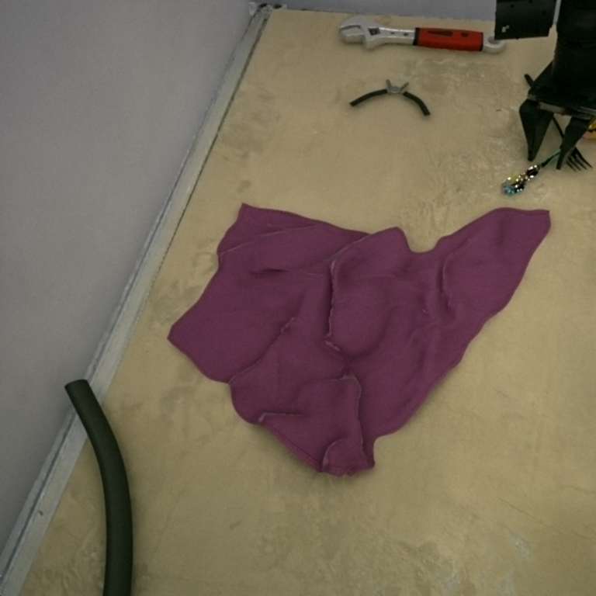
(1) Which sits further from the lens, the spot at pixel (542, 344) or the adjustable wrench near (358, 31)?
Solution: adjustable wrench near (358, 31)
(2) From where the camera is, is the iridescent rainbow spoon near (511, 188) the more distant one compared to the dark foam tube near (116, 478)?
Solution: Yes.
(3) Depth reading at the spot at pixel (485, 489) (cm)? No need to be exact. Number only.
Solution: 53
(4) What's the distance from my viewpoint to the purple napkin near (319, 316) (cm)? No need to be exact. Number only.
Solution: 62
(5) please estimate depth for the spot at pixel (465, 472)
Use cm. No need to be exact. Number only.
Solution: 54
